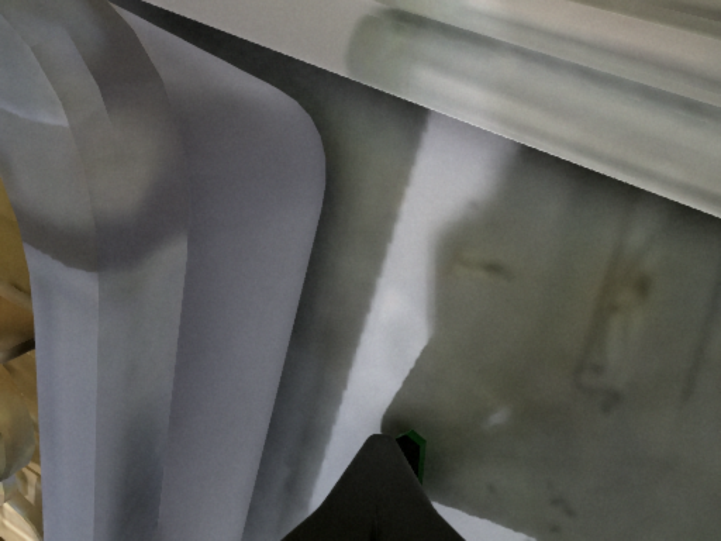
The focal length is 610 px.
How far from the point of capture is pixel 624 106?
0.064m

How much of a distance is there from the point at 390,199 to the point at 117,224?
0.057 meters

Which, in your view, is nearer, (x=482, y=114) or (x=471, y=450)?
(x=482, y=114)

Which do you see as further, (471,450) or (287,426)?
(287,426)

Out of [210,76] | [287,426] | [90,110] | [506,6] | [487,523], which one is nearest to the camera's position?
[90,110]

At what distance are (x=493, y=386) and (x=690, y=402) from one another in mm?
28

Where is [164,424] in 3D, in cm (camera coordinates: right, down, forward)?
(-2.0, 1.5, 6.1)

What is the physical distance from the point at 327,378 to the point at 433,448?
2.4cm

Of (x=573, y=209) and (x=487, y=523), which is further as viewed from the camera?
(x=487, y=523)

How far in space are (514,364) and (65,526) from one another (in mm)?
63

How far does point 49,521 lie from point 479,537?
7.2 centimetres

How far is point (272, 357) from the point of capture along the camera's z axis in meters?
0.112

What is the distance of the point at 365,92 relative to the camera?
0.093 m

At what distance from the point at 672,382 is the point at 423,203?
4.2 cm

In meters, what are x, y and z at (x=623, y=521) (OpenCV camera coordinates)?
(0.040, 0.038, 0.092)

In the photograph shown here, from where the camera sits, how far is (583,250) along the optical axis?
8.2 cm

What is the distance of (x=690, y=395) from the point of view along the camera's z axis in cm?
8.0

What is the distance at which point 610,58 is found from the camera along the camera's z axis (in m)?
0.063

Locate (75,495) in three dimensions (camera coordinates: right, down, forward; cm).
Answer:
(-2.9, 2.2, 6.1)

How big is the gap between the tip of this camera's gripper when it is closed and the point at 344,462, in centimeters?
1.2

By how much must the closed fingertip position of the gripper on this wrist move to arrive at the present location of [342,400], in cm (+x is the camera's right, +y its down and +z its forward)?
(-0.7, -1.1, 0.3)

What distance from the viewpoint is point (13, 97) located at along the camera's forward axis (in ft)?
0.143

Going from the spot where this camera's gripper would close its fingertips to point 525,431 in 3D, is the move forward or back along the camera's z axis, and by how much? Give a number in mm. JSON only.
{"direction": "back", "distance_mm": 18}

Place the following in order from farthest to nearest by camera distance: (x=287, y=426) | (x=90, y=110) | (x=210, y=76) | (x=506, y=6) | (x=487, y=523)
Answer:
(x=287, y=426), (x=487, y=523), (x=210, y=76), (x=506, y=6), (x=90, y=110)

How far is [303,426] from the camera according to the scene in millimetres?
126

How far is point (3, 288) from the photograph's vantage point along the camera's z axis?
67 mm

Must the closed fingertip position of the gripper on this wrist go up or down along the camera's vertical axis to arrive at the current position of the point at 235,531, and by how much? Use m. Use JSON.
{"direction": "down", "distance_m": 0.025}
